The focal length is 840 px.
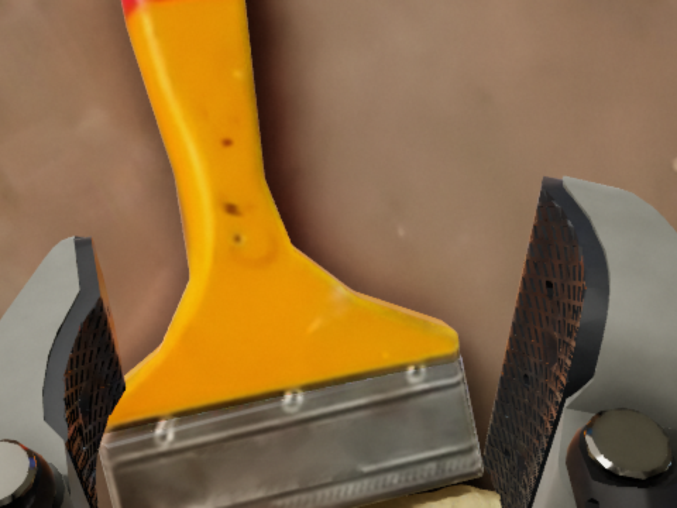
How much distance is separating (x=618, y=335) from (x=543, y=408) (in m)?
0.024

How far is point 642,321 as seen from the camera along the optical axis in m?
0.085

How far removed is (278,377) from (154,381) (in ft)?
0.103

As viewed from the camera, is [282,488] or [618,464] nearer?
[618,464]

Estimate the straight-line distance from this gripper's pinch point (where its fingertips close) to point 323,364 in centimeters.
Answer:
8.5

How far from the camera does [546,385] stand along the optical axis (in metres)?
0.106

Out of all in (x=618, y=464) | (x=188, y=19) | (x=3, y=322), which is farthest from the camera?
(x=188, y=19)

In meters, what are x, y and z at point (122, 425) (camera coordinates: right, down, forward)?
(-0.055, 0.043, 0.210)

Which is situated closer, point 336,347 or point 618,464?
point 618,464

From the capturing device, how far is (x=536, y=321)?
0.108 meters

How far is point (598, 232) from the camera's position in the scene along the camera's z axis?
9.2 cm

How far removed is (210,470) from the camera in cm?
21.1

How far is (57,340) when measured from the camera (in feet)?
0.347

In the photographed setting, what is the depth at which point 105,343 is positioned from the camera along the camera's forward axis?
115mm

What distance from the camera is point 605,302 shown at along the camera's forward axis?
0.087m

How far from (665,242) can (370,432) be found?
0.441 feet

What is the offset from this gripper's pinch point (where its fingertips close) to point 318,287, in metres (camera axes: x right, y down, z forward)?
(-0.001, 0.010, 0.078)

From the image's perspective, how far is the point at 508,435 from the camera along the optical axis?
4.94 inches

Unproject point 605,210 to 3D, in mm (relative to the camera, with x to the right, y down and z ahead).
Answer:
(30, -5, 95)

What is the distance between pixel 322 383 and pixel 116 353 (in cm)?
10.0

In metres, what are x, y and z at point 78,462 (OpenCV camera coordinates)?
(-0.032, 0.025, 0.101)

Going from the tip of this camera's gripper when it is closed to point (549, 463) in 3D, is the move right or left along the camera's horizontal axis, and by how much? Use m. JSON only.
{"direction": "right", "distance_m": 0.028}

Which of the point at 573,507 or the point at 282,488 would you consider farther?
the point at 282,488

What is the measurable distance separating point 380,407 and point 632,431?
0.137 m

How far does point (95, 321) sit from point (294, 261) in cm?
10.1

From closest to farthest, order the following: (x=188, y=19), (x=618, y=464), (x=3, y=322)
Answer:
(x=618, y=464) → (x=3, y=322) → (x=188, y=19)

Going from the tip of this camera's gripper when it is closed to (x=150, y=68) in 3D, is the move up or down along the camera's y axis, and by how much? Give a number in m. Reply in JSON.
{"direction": "up", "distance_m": 0.043}
